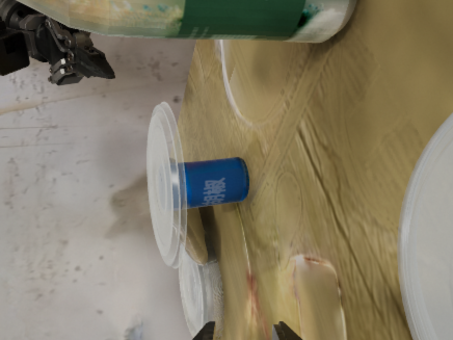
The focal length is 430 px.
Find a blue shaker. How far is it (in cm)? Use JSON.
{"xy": [200, 189], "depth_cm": 37.0}
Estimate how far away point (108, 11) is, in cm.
19.0
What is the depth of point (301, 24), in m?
0.222
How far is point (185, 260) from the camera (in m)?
0.549
